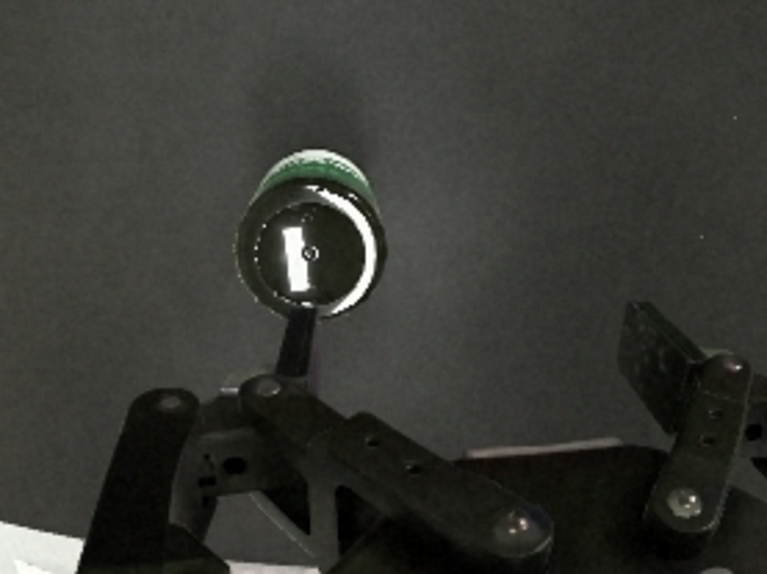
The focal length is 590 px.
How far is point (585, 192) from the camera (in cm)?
35.8
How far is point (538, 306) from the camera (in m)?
0.381
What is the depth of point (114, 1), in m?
0.315
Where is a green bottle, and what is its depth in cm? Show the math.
Pixel: (308, 192)
Opposite edges: (236, 234), (384, 234)
Span in pixels = 384 - 236 = 148 px
Physical span ~ 6.1 cm
Distance from the camera = focal length * physical span / span in pixels = 590 * 6.1 / 148 = 24.3 cm
